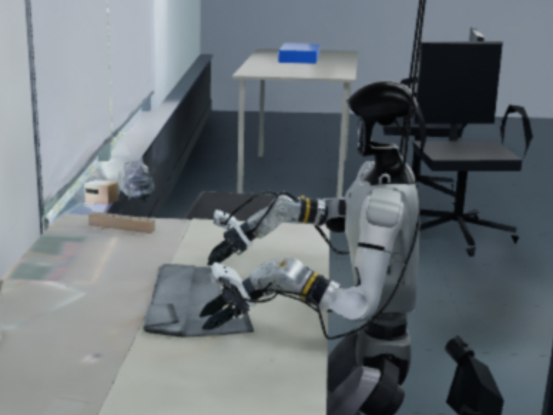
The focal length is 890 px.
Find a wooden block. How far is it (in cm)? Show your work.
Pixel: (101, 218)
Edges: (88, 218), (155, 226)
Size in the image = sqrt((155 - 88)**2 + (226 - 218)**2) = 67 px
True size ~ 20.1 cm
Distance from the camera = focal length * true size / size in the image = 890 * 20.1 / 67 = 267.0 cm
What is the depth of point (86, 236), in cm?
245.5
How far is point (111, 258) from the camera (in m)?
2.288
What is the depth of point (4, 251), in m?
2.734
